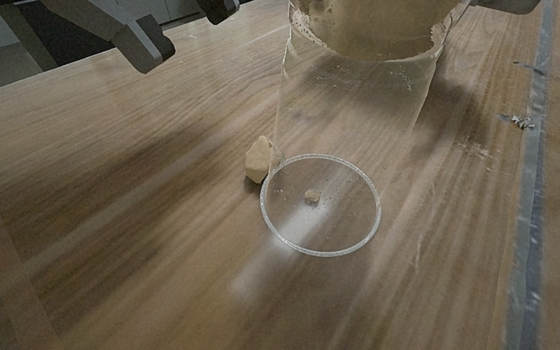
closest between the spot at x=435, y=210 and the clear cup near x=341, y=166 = clear cup near x=341, y=166
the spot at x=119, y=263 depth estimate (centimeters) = 16.2
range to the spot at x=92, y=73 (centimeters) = 30.0
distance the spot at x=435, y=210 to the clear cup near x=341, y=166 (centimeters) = 12.8
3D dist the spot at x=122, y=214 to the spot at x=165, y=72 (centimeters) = 19.2
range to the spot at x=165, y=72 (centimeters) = 30.6
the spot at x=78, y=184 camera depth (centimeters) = 20.1
